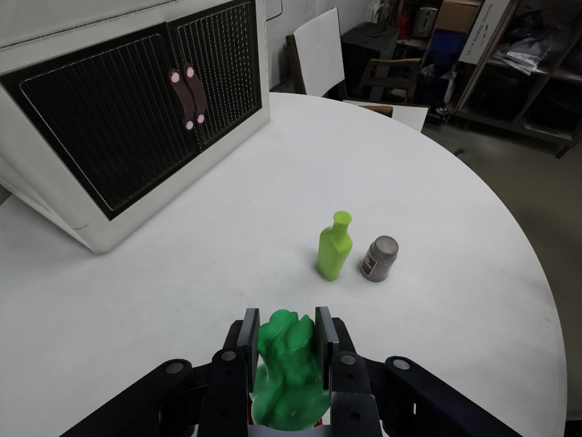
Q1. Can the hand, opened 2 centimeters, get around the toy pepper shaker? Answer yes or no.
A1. no

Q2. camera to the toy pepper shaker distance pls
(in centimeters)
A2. I'd say 37.8 centimeters.

